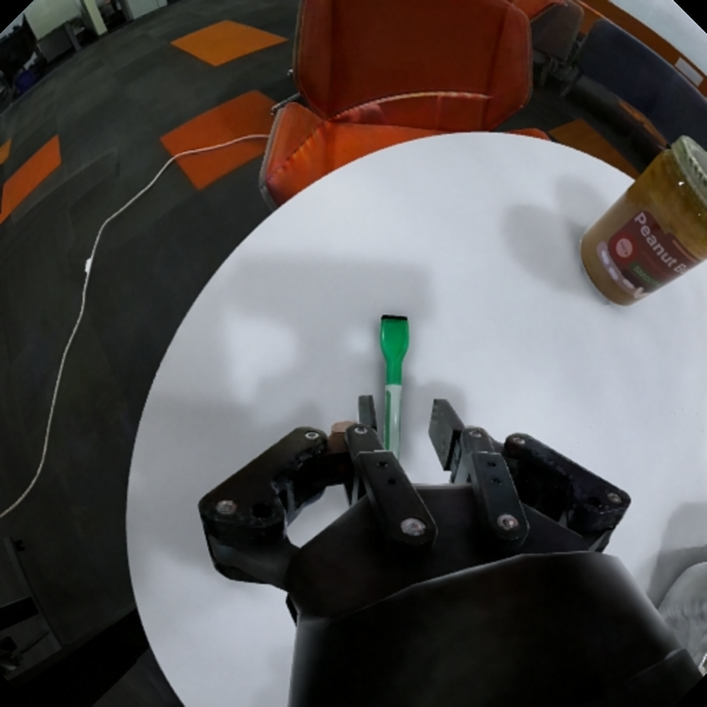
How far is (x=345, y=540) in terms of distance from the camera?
71 millimetres

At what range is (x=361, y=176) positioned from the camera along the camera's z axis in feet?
0.880

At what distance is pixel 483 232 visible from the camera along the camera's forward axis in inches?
10.10

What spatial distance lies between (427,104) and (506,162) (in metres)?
0.555

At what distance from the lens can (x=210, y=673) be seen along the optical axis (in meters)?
0.154

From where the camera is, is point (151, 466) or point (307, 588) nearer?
point (307, 588)

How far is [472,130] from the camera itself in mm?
701

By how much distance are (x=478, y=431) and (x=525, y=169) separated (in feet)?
1.025

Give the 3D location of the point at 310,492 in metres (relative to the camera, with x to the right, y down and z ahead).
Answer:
(-0.017, 0.053, 0.118)

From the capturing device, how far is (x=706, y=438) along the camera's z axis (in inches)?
8.32

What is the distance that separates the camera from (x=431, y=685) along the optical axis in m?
0.023

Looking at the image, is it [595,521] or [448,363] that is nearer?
[595,521]

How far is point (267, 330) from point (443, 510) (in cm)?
17.9

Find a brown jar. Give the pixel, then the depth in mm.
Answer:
(633,239), 181 mm

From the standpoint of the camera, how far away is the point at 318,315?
0.231 metres

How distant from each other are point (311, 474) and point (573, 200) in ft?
1.218

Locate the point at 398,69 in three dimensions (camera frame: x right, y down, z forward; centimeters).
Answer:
(10.7, -67.5, 57.1)

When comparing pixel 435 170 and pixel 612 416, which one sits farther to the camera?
pixel 435 170
